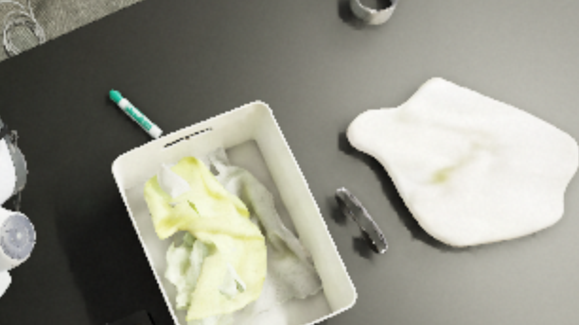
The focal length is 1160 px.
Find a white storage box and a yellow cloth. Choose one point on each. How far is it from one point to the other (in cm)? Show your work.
White storage box: at (237, 135), depth: about 208.7 cm
Yellow cloth: at (207, 203), depth: about 198.4 cm
Gap across the image: about 12.9 cm
Depth gap = 208.7 - 198.4 = 10.3 cm
Straight-line distance = sqrt(gap across the image^2 + depth gap^2) = sqrt(12.9^2 + 10.3^2) = 16.5 cm
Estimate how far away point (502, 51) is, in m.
2.189
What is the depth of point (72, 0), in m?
3.024
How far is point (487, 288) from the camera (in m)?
2.039
